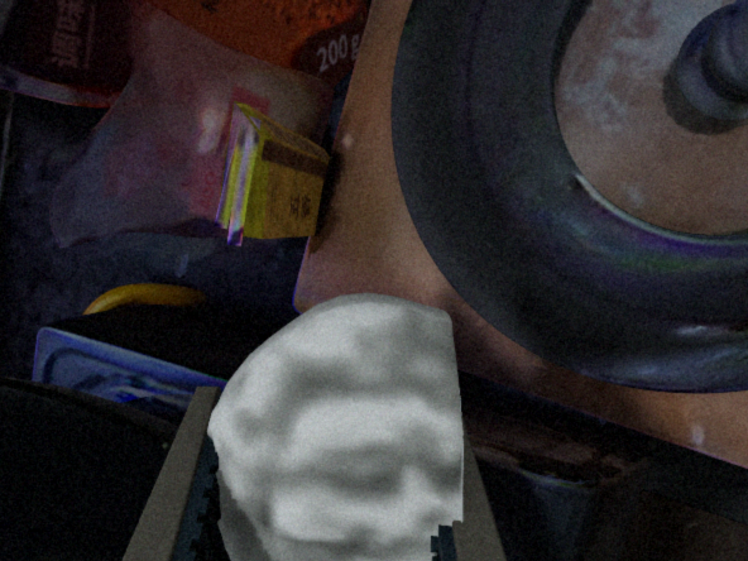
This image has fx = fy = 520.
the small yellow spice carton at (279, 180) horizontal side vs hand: Left
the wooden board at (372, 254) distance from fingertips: 241 millimetres
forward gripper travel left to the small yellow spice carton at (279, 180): 189 millimetres
